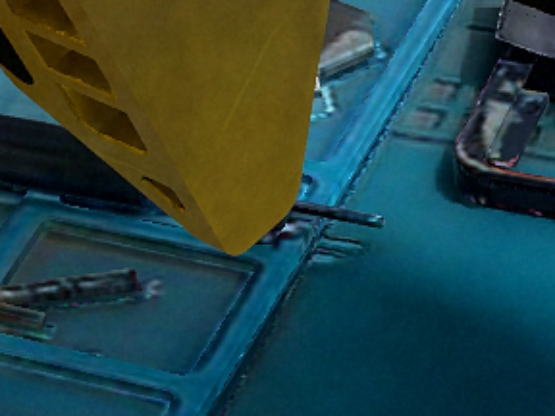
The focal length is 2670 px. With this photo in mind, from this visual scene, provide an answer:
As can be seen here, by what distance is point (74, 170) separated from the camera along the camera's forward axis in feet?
1.438

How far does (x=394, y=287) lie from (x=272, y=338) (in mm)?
22

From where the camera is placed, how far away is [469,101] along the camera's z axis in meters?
0.460

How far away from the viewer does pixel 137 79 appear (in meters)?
0.312

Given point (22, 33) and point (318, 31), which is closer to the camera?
point (22, 33)

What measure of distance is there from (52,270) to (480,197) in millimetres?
70

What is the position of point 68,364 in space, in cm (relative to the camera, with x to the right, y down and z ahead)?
(-3.2, 2.4, 40.9)

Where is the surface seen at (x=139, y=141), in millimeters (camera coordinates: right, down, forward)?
(-17, -8, 329)

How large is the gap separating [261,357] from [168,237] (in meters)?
0.032

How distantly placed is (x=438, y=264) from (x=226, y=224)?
0.094m

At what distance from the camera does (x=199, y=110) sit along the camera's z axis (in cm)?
32.4

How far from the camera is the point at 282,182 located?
1.131ft

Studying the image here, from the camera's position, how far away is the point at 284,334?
41.4 centimetres

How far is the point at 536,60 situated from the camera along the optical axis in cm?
46.8

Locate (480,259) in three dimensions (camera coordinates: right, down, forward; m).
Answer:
(0.032, 0.008, 0.426)

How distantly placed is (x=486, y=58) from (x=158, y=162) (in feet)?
0.505

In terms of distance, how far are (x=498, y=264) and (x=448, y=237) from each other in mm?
11

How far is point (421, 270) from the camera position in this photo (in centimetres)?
42.5

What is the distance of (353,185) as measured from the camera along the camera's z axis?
1.454 feet
